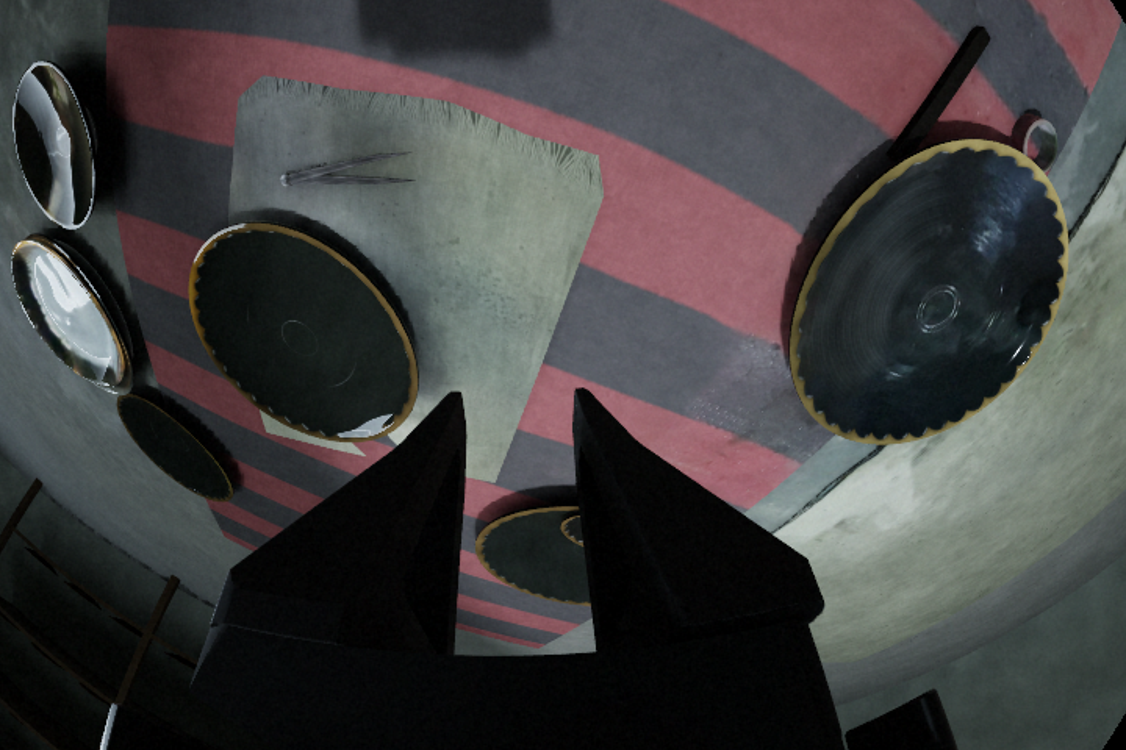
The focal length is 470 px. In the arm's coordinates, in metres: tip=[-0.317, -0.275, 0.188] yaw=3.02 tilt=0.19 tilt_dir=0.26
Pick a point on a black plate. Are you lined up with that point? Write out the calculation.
Black plate: pixel (968, 225)
Where the gripper would land: (581, 147)
Gap right in the picture ≈ 0.353 m
Gap up in the picture ≈ -0.002 m
Picture right, in the arm's axes = (cos(yaw), sin(yaw)) = (cos(3.02), sin(3.02)) = (-0.993, 0.121)
Picture up, in the arm's axes = (-sin(yaw), cos(yaw)) = (-0.121, -0.993)
Move = gap right × picture right + gap up × picture up = 0.353 × (-0.993, 0.121) + (-0.002) × (-0.121, -0.993) = (-0.350, 0.045) m
Goal = tip + move = (-0.317, -0.275) + (-0.350, 0.045) = (-0.667, -0.230) m
Length of the move = √((-0.350)² + 0.045²) = 0.353 m
Lined up (within 0.02 m)? 0.353 ≥ 0.02, so no
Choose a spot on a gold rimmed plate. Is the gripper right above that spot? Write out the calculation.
Gold rimmed plate: pixel (321, 358)
Where the gripper would land: (581, 147)
Gap right in the picture ≈ -0.278 m
Gap up in the picture ≈ -0.224 m
Picture right, in the arm's axes = (cos(yaw), sin(yaw)) = (cos(3.02), sin(3.02)) = (-0.993, 0.121)
Picture up, in the arm's axes = (-sin(yaw), cos(yaw)) = (-0.121, -0.993)
Move = gap right × picture right + gap up × picture up = -0.278 × (-0.993, 0.121) + (-0.224) × (-0.121, -0.993) = (0.303, 0.189) m
Goal = tip + move = (-0.317, -0.275) + (0.303, 0.189) = (-0.014, -0.086) m
Length of the move = √(0.303² + 0.189²) = 0.357 m
Lined up (within 0.02 m)? 0.357 ≥ 0.02, so no
